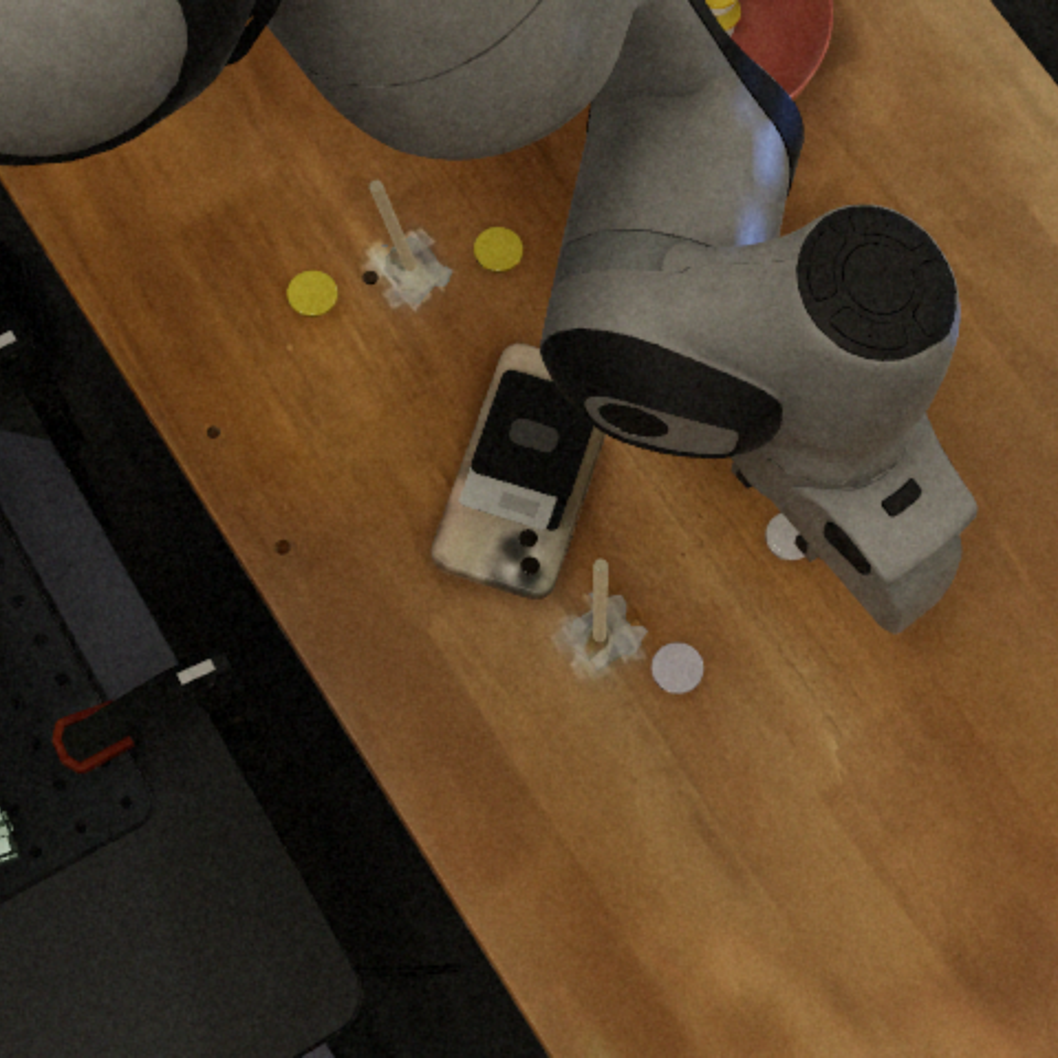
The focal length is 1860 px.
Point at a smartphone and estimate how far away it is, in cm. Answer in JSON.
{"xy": [494, 523], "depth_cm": 105.0}
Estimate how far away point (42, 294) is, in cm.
188.3
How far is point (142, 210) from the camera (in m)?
1.10
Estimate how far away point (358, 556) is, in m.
1.05
